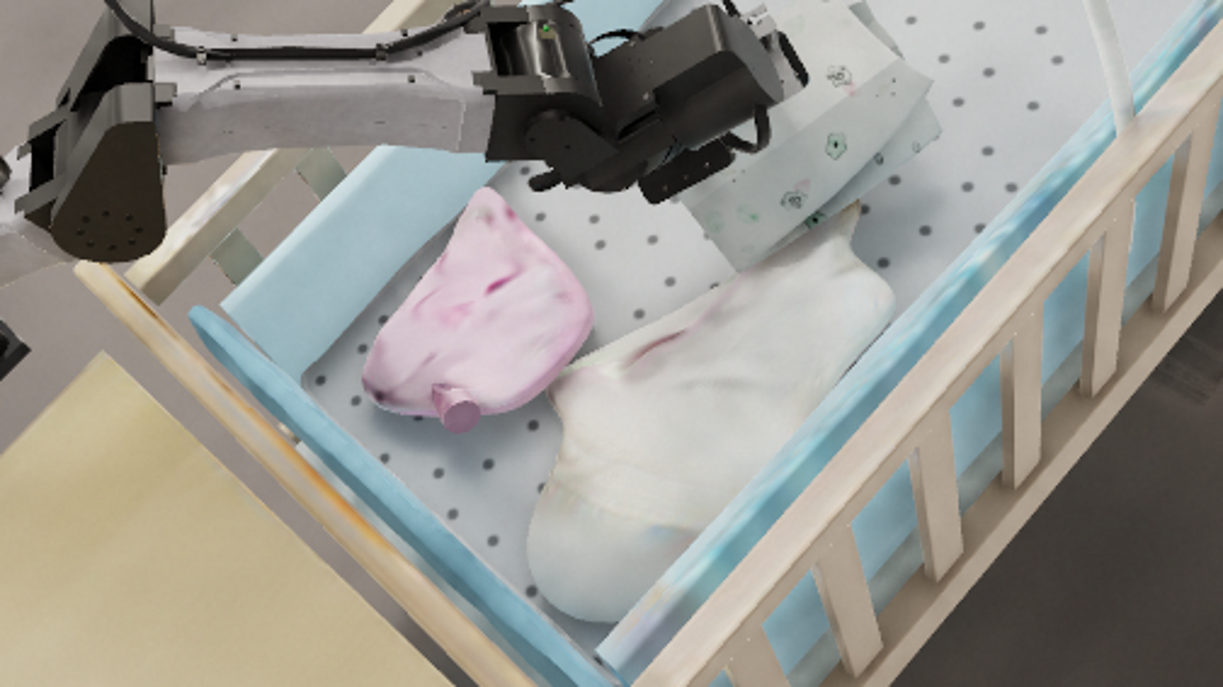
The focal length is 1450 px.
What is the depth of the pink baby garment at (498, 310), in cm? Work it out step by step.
Physical span ~ 16.4 cm
Opposite edges: (428, 414), (545, 244)
Apparent span = sqrt((545 - 428)**2 + (414 - 244)**2) = 206 px
Depth = focal length * physical span / apparent span = 1450 * 16.4 / 206 = 115.4 cm
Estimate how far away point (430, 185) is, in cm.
117.9
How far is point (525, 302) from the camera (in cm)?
109.9
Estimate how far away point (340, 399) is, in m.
1.168
